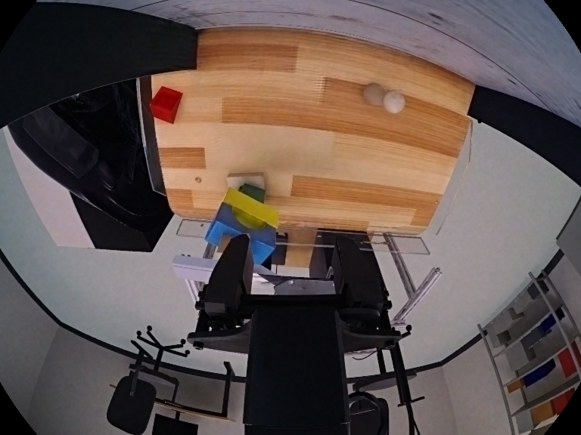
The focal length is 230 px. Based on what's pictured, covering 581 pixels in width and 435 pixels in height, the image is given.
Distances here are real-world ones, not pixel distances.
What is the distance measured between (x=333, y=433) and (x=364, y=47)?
276mm

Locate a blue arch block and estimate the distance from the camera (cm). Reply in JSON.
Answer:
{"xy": [263, 236], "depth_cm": 21.0}

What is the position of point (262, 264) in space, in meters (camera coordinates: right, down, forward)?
(-0.049, 0.083, 0.398)

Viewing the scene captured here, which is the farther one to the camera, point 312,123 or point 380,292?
point 312,123

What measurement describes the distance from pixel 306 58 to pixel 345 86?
5.0cm

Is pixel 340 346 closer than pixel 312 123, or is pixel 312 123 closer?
pixel 340 346

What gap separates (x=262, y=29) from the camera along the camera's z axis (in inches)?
6.75

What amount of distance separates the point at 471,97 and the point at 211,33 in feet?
1.017

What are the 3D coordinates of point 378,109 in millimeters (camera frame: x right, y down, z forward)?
(97, -119, 222)

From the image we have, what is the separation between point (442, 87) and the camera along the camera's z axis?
19.6 cm

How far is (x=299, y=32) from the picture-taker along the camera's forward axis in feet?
0.573

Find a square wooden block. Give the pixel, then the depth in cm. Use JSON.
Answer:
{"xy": [235, 180], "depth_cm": 26.4}

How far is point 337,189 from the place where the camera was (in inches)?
11.23

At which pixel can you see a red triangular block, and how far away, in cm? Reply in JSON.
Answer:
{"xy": [168, 103], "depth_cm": 20.2}

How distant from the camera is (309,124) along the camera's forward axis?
236 millimetres

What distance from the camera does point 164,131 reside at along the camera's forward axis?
234mm

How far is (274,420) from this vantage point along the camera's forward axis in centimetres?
4.3

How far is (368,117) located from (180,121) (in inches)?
8.38

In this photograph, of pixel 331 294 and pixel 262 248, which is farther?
pixel 262 248

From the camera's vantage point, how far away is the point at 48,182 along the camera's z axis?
1.020ft
